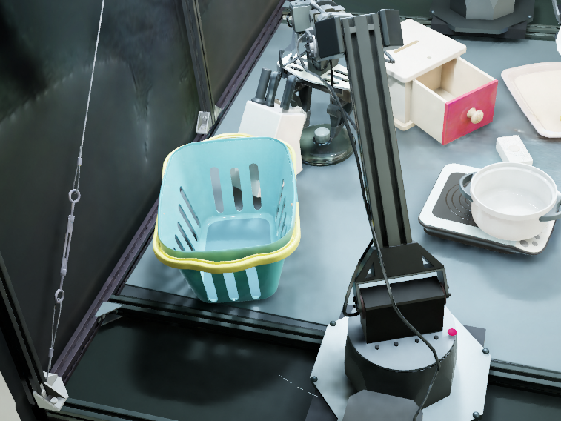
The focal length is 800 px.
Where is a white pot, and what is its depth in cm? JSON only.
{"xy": [495, 195], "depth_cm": 118.4}
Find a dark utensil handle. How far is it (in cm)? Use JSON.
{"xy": [284, 108], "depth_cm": 123.2}
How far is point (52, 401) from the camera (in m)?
0.98
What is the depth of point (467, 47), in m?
1.59
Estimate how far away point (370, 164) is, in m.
0.88
